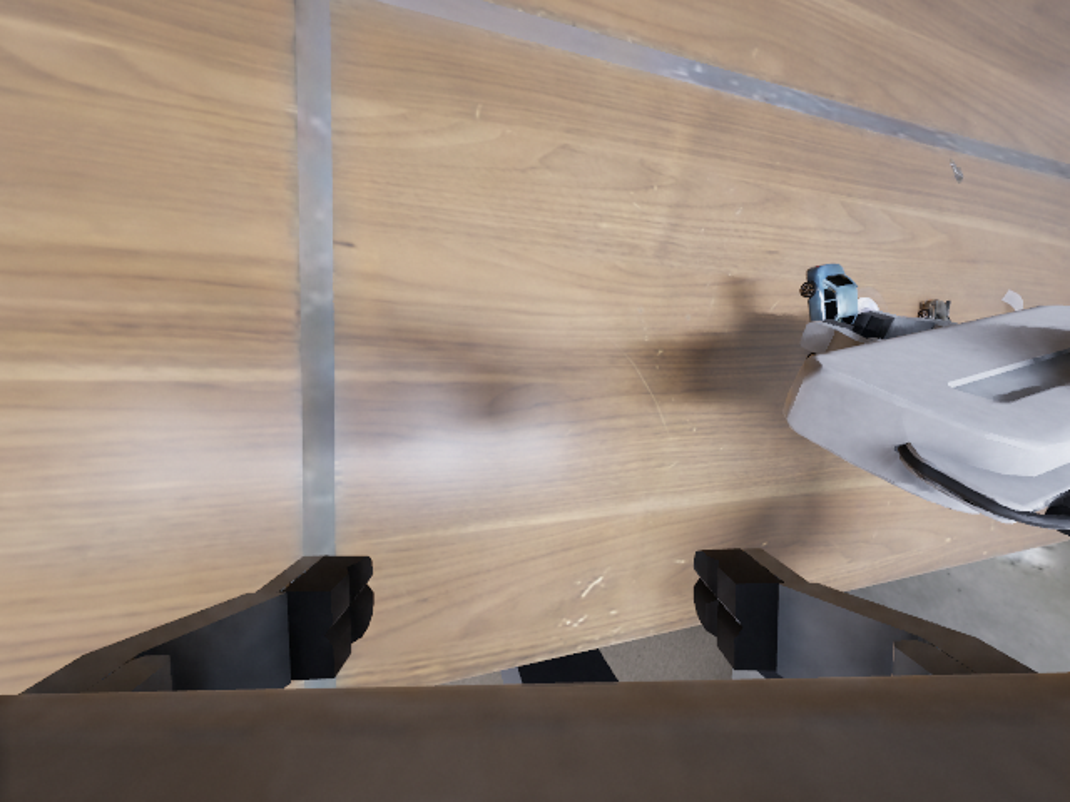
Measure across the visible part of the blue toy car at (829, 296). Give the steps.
Actual size ≈ 3.6 cm
Opposite edges: (829, 263), (829, 319)
Size in pixels = 319 − 263 = 56 px
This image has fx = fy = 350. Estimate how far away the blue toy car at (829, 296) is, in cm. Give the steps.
Depth = focal length × actual size / size in pixels = 350 × 3.6 / 56 = 22.5 cm
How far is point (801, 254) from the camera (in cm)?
32.3
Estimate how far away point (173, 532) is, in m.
0.20
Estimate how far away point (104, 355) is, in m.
0.19
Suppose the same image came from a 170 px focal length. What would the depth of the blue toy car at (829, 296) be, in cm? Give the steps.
Depth = focal length × actual size / size in pixels = 170 × 3.6 / 56 = 10.9 cm
